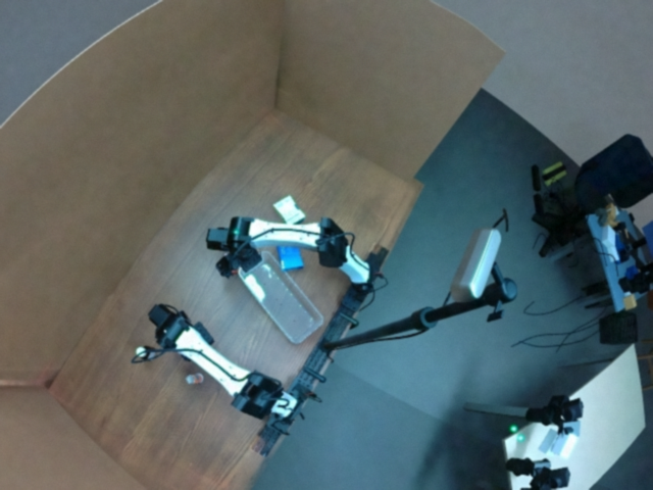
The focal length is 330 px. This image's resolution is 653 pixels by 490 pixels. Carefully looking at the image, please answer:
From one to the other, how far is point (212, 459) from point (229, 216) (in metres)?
0.899

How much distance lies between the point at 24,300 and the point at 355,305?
42.03 inches

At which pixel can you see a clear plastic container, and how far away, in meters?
[306,321], 1.151 meters

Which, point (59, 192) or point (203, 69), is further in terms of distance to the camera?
point (203, 69)

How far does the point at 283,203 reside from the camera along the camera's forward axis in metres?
1.257

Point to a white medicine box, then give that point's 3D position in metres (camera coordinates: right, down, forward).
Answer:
(286, 212), at (-0.153, -0.122, 1.245)

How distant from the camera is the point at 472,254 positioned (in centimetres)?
30.2

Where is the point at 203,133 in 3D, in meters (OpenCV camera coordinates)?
(-0.440, -0.400, 1.080)

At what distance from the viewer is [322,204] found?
52.61 inches

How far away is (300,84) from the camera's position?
127.0 cm

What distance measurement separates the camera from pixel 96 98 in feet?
1.821

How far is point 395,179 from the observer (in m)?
1.459

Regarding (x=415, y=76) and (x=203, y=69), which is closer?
(x=203, y=69)

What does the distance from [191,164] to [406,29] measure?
883 mm

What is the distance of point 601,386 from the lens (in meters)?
1.300

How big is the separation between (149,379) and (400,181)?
131.1 cm

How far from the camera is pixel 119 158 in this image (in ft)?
2.451

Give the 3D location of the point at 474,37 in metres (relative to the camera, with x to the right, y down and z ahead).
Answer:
(0.435, -0.609, 0.766)
